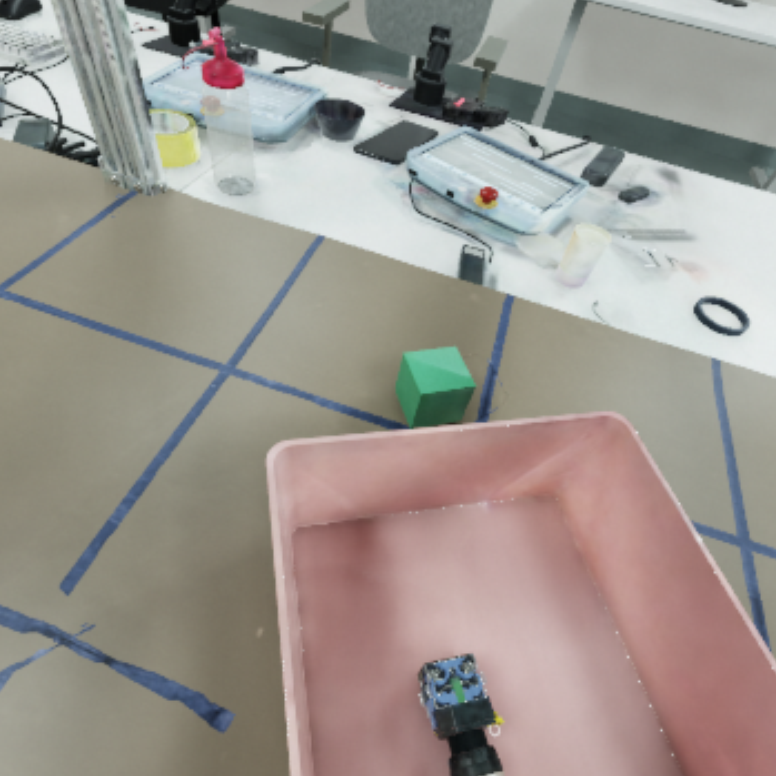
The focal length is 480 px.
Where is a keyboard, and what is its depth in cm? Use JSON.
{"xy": [25, 43], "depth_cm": 94.4}
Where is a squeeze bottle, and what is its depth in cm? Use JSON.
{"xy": [232, 116], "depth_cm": 66.2}
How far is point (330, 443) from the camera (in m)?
0.282
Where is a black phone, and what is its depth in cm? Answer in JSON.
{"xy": [405, 134], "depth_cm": 94.9}
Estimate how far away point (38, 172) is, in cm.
58.5
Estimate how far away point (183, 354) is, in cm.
44.2
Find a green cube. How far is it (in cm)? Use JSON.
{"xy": [436, 372], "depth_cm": 40.0}
